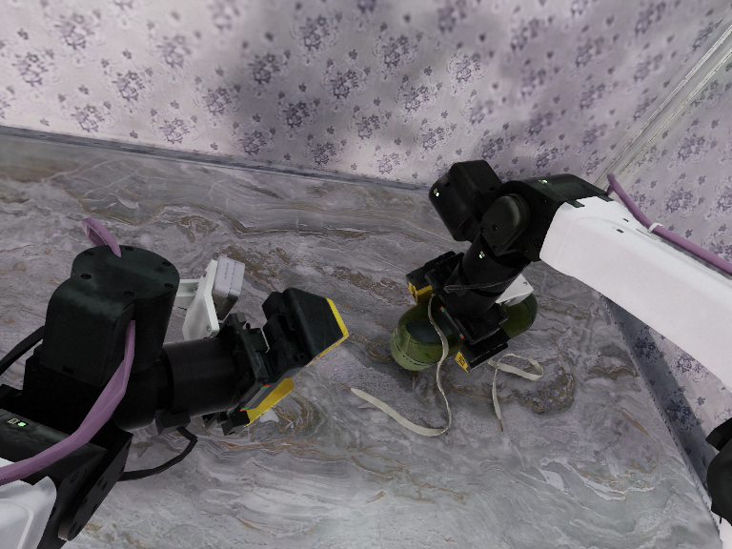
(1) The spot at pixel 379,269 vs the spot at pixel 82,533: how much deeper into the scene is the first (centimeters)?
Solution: 29.8 cm
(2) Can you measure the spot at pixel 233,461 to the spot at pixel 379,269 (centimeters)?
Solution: 34.4 cm
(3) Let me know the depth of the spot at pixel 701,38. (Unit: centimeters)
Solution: 73.6 cm
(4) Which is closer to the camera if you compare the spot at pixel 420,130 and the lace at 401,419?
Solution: The lace at 401,419
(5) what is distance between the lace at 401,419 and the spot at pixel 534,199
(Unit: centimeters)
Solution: 32.1 cm
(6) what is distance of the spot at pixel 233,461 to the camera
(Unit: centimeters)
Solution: 50.8 cm
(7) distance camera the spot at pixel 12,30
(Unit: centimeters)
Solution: 59.1 cm
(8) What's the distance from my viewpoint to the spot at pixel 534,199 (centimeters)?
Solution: 39.7 cm
